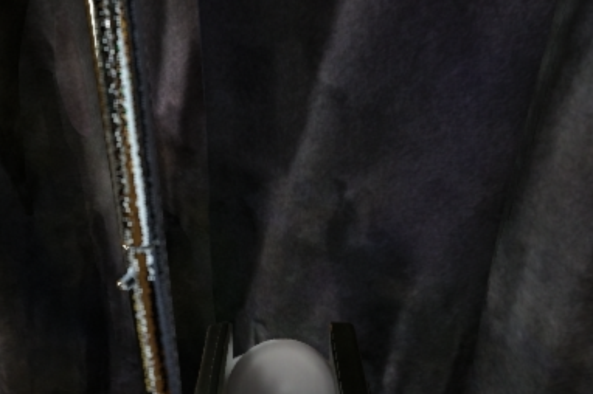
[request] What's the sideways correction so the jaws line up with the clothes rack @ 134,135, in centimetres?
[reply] Left 6.7 centimetres
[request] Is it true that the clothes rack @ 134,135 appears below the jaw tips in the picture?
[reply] No
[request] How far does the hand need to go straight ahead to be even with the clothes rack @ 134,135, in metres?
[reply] Approx. 0.120 metres
